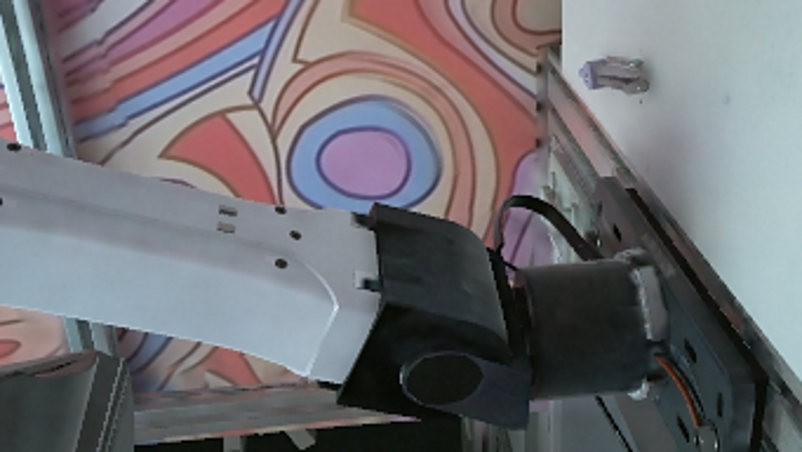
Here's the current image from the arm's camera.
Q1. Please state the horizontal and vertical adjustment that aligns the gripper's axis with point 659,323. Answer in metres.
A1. right: 0.10 m, down: 0.14 m

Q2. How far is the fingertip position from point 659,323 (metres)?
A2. about 0.36 m

